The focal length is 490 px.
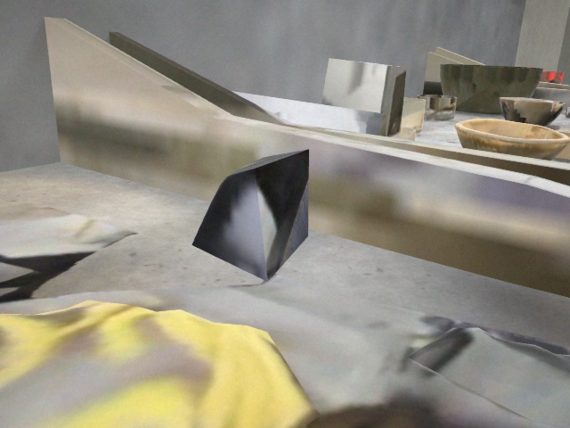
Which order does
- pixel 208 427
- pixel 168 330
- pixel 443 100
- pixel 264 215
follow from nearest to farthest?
pixel 208 427 < pixel 168 330 < pixel 264 215 < pixel 443 100

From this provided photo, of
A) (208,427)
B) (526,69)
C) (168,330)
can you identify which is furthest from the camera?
(526,69)

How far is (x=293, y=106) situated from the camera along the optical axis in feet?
1.201

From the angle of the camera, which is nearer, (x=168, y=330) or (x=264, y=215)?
(x=168, y=330)

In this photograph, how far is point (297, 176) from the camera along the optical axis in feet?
0.777

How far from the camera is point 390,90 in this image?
0.378 meters

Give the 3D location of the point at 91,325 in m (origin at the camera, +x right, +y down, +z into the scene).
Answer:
(-0.061, 0.035, 0.154)

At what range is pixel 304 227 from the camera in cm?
25.2

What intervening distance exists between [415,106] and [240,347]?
1.746 ft

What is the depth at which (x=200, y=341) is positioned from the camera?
0.147 metres

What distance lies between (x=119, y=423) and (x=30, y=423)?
2.4 centimetres

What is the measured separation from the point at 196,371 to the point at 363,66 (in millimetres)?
299

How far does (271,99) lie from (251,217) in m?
0.182

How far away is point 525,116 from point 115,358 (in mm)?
727

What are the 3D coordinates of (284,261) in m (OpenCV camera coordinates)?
(0.000, 0.023, 0.231)

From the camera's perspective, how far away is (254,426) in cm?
12.6

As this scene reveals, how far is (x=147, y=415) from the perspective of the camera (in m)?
0.121

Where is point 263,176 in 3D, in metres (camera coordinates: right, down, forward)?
(-0.009, -0.016, 0.213)

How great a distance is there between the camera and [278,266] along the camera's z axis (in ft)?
0.735

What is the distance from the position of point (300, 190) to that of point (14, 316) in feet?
0.438

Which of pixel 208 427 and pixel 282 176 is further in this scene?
pixel 282 176

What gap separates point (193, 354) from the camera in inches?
5.53
